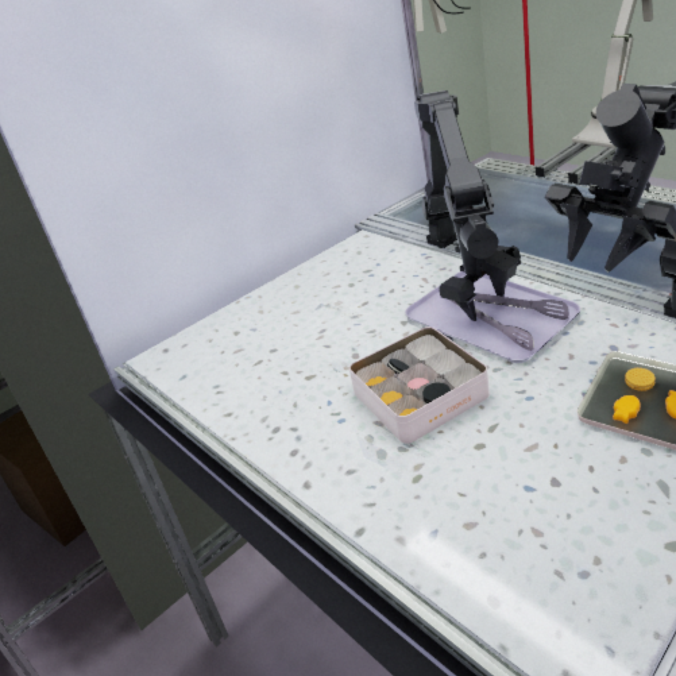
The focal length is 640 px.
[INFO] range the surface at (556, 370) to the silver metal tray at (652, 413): 17.9 cm.
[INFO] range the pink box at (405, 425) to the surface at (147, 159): 76.3 cm.
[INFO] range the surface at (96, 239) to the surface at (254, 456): 55.4 cm.
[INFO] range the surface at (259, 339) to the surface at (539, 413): 60.3 cm.
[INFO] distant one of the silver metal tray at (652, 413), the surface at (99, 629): The surface at (99, 629).
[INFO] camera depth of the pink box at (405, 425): 100.2 cm.
